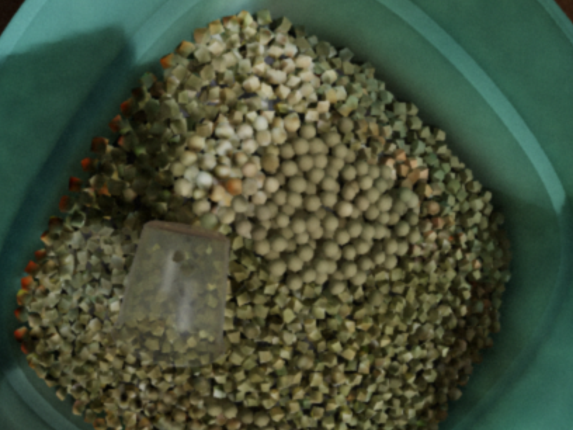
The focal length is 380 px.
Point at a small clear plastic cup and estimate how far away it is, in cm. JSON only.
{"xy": [190, 335], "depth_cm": 12.2}
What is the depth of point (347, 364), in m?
0.16
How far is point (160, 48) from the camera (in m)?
0.12
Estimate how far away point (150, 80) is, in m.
0.13
